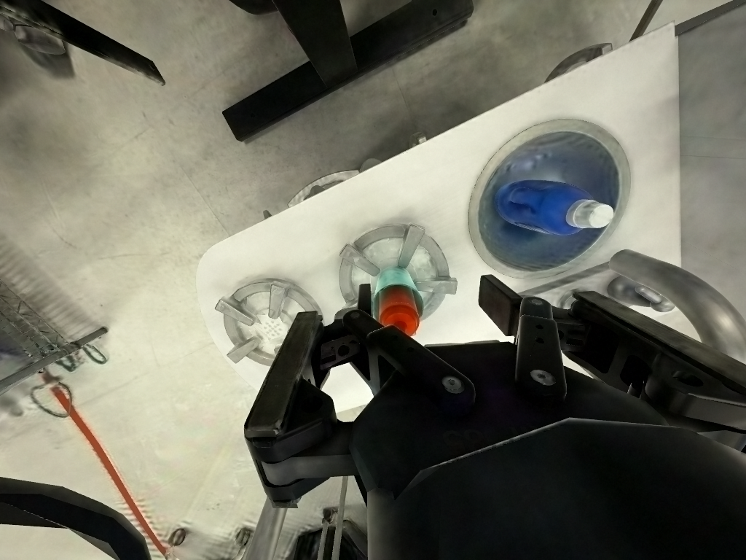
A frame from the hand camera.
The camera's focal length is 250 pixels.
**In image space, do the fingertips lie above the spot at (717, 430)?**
yes

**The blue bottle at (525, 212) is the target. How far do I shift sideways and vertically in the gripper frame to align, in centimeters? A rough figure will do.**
right 13, then up 3

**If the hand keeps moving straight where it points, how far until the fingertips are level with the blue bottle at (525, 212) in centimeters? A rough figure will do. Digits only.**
12

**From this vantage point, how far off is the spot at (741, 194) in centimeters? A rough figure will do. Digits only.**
22

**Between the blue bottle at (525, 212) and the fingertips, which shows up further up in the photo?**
the blue bottle at (525, 212)

